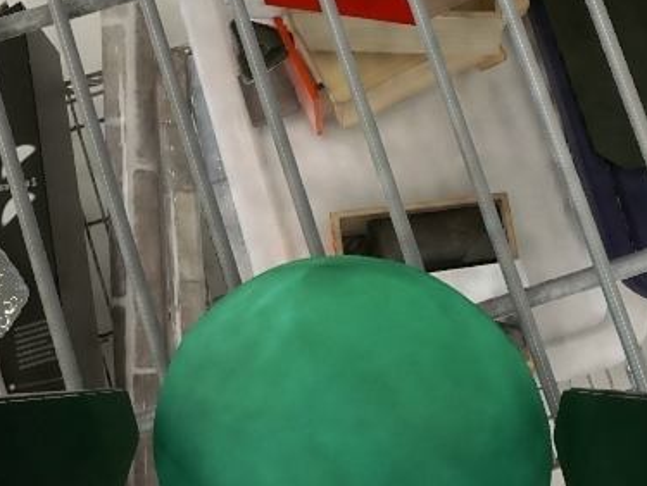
**Question:** From where this photo was taken, how far away is the point at (418,378)? [m] No need to be exact.
**Answer:** In camera coordinates, the point at (418,378) has a depth of 0.10 meters.

**Question:** Determine whether the point at (565,361) is positioned farther from the camera than the green round ball at (301,473). Reply YES or NO.
**Answer:** YES

**Question:** How far does the camera sit from the point at (640,137)? [m] No need to be exact.
**Answer:** The point at (640,137) is at a depth of 0.17 meters.

**Question:** i need the depth for the point at (318,424)
[m] No need to be exact.
**Answer:** The depth at the point at (318,424) is 0.10 meters.

**Question:** Please tell me the depth of the point at (366,195) as seen from the camera. [m] No need to be exact.
**Answer:** The point at (366,195) is at a depth of 0.60 meters.

**Question:** What's the distance to the point at (475,380) from the camera position? [m] No need to be exact.
**Answer:** The estimated depth of the point at (475,380) from the camera is 0.11 meters.

**Question:** What's the distance from my viewpoint to the point at (630,464)? [m] No need to be exact.
**Answer:** The distance from the camera to the point at (630,464) is 0.09 meters.

